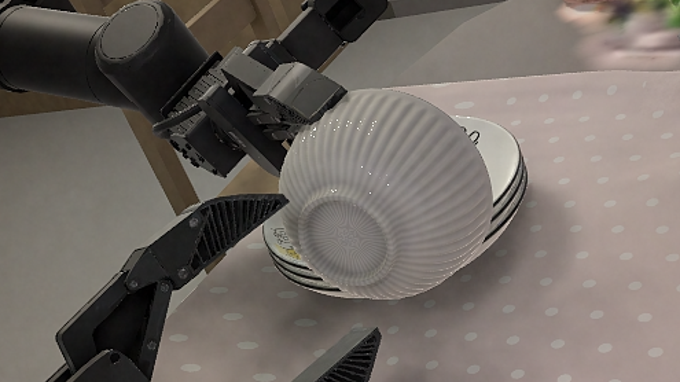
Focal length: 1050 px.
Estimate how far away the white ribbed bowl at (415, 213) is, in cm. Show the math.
Physical size ≈ 10.8 cm
Opposite edges: (299, 256), (467, 134)
Size in pixels = √((467 − 299)² + (256 − 134)²) = 208 px
Distance = focal length × physical size / size in pixels = 1050 × 10.8 / 208 = 54.5 cm
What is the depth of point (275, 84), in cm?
58.9
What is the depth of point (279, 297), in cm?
84.7
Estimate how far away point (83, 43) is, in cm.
87.2
